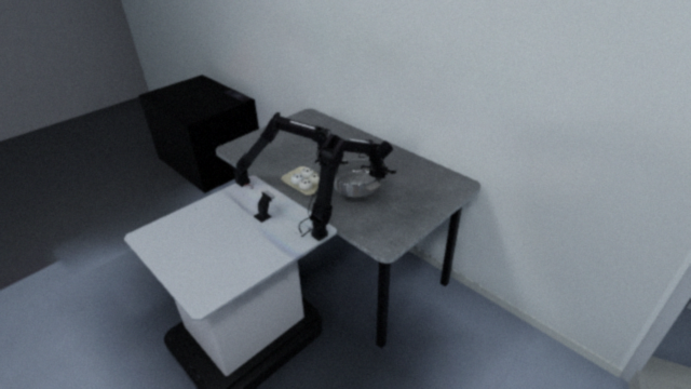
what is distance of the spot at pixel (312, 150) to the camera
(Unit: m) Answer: About 2.58 m from the camera.
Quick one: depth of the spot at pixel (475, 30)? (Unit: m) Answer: The depth is 1.93 m.
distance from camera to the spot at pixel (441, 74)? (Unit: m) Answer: 2.16 m.
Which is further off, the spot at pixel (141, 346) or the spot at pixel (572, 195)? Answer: That's the spot at pixel (141, 346).
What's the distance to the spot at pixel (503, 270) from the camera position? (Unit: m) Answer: The spot at pixel (503, 270) sits about 2.44 m away.
